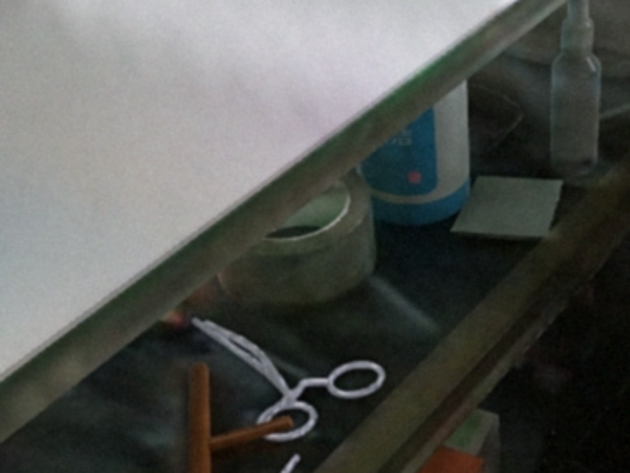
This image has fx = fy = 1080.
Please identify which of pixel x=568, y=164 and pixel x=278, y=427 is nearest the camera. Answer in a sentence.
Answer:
Of pixel x=568, y=164 and pixel x=278, y=427, nearest the camera position is pixel x=278, y=427.
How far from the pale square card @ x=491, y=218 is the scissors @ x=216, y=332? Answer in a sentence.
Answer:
The estimated distance from the pale square card @ x=491, y=218 to the scissors @ x=216, y=332 is 7.8 inches.
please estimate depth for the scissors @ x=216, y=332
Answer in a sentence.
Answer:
Relative to the camera, the scissors @ x=216, y=332 sits at a depth of 25.8 inches.
